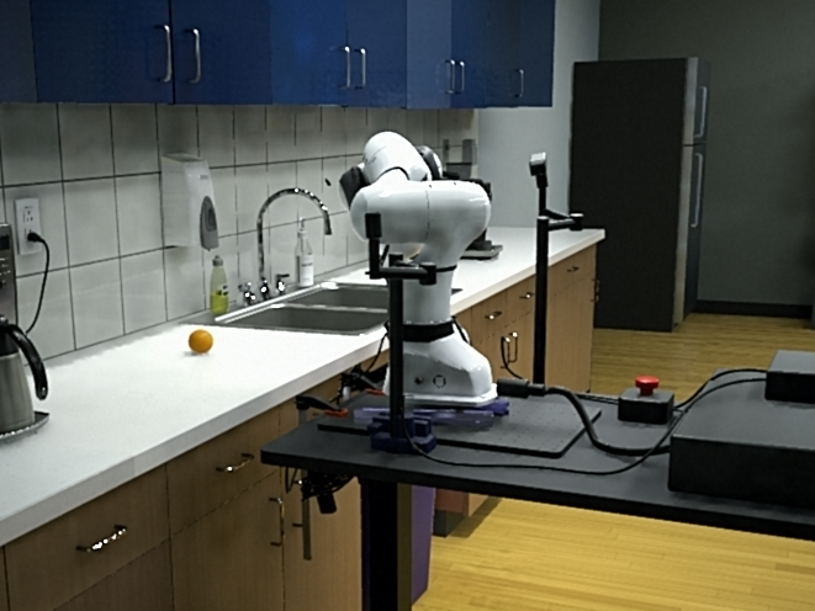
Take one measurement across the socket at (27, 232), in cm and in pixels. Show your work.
Actual size: about 12.2 cm
Opposite edges: (25, 198), (29, 253)
Size in pixels = sqrt((29 - 25)^2 + (253 - 198)^2) = 55 px
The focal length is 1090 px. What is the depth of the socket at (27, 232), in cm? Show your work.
Distance = focal length * actual size / size in pixels = 1090 * 12.2 / 55 = 241.8 cm
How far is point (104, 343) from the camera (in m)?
2.718
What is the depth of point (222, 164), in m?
3.181
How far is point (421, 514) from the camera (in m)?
3.149
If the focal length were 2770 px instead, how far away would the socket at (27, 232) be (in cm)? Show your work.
Distance = focal length * actual size / size in pixels = 2770 * 12.2 / 55 = 614.4 cm
